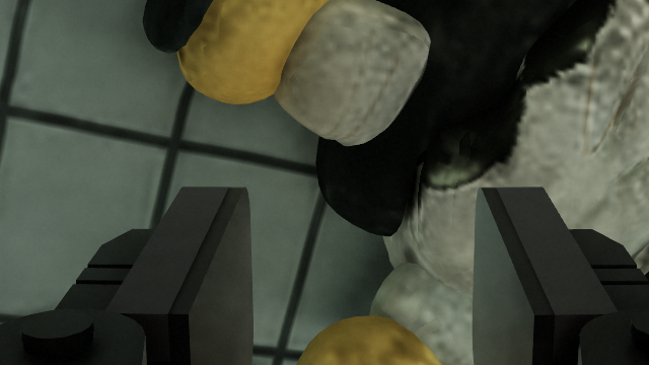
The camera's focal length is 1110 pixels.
Of the surface at 572,299 and the surface at 237,12, the camera is farther from the surface at 237,12.
Depth comparison of the surface at 256,340 and the surface at 499,318: the farther is the surface at 256,340.
The camera's distance to the surface at 522,326 comes out to nine centimetres.
Measured from the camera, the surface at 574,37 is twenty centimetres away.
The camera sees the surface at 594,197 at a depth of twenty centimetres.
